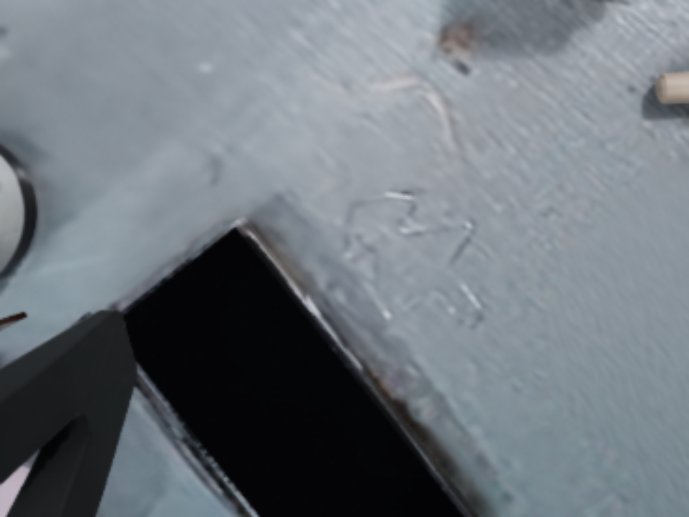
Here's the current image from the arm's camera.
nearer the camera, the spot at pixel 79,455 or the spot at pixel 603,6	The spot at pixel 79,455.
depth at the spot at pixel 391,126	30.5 cm.
the black smartphone at 282,429 distance from lens	32.2 cm.
the spot at pixel 462,502 ↔ the black smartphone at 282,429 distance	8.0 cm.
range to the spot at pixel 517,275	30.9 cm.
the spot at pixel 425,501 depth	31.9 cm.
distance camera to the spot at pixel 15,232	31.4 cm.
estimated depth of the spot at pixel 462,502	31.8 cm.
